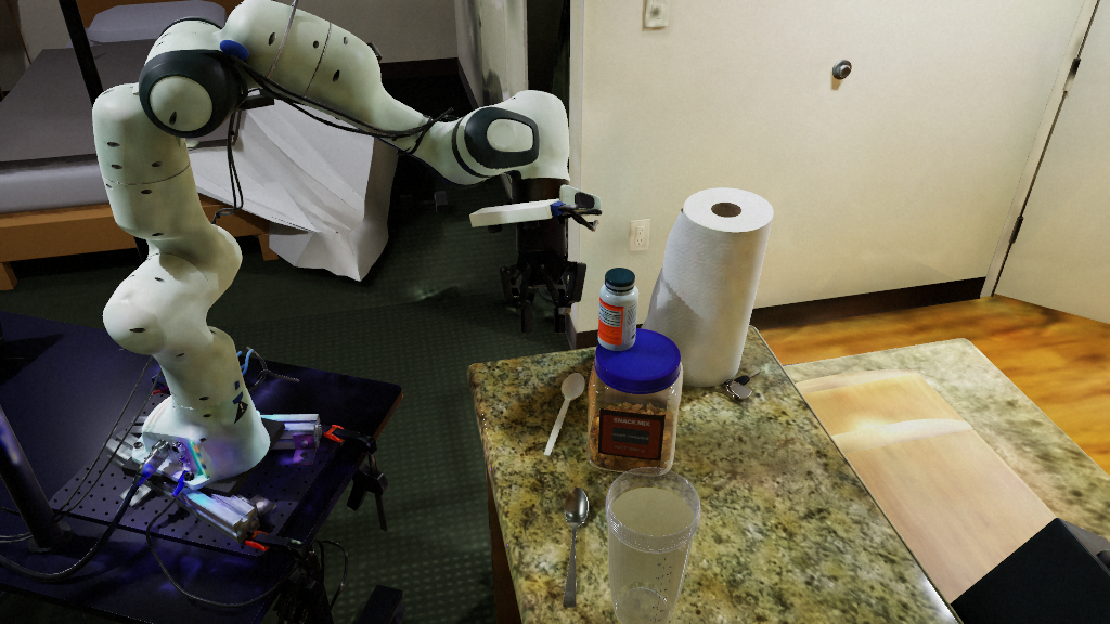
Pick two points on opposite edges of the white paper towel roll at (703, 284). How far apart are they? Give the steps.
True size ≈ 14.9 cm
Edge pixels: (659, 274), (755, 297)
Size in the image = sqrt((755 - 659)^2 + (297 - 274)^2) = 99 px
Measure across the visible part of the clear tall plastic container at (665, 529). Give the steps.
True size ≈ 8.8 cm
Edge pixels: (608, 545), (691, 545)
Size in the image = 691 - 608 = 83 px
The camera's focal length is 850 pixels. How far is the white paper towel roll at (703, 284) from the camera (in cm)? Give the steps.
Distance = focal length * true size / size in the image = 850 * 14.9 / 99 = 127.9 cm
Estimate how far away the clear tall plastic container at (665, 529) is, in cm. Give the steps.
Distance = focal length * true size / size in the image = 850 * 8.8 / 83 = 90.1 cm
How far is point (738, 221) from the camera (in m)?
1.194
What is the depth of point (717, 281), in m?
1.214
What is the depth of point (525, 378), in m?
1.348
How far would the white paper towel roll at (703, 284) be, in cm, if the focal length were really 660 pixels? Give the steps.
Distance = focal length * true size / size in the image = 660 * 14.9 / 99 = 99.3 cm
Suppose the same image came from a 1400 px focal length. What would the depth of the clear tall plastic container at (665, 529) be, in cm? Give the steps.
Distance = focal length * true size / size in the image = 1400 * 8.8 / 83 = 148.4 cm
